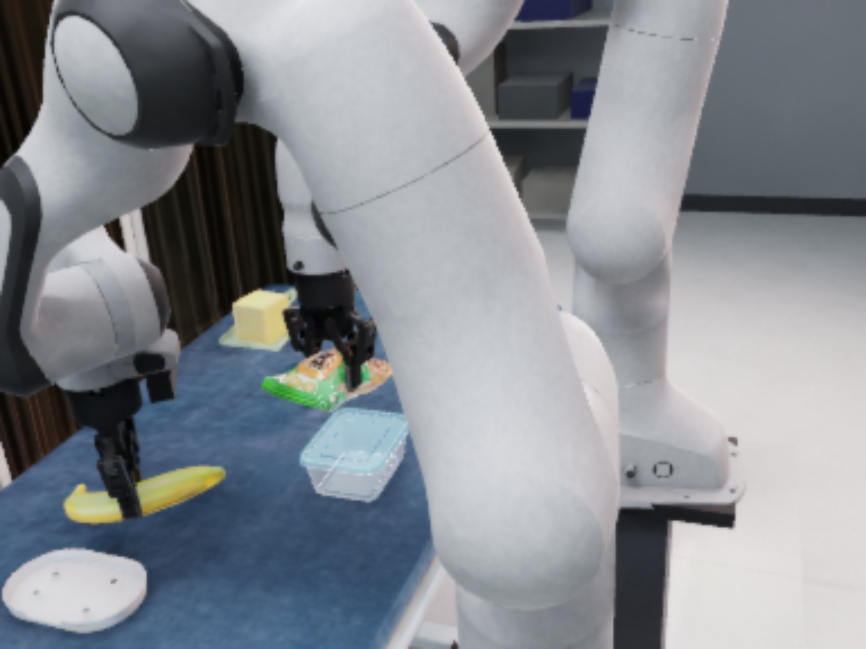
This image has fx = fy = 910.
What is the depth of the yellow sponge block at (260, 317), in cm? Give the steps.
Real span ≈ 9.3 cm
Edges: (260, 291), (260, 341)
Span in the image = 341 − 291 = 50 px
Depth = focal length × real span ÷ span in the image = 910 × 9.3 ÷ 50 = 169.3 cm
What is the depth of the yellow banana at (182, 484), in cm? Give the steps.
Real span ≈ 10.5 cm
Edges: (139, 499), (225, 471)
Span in the image = √((225 − 139)² + (499 − 471)²) = 90 px
Depth = focal length × real span ÷ span in the image = 910 × 10.5 ÷ 90 = 106.2 cm
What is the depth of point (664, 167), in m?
0.92
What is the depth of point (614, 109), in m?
0.93
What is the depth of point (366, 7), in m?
0.47
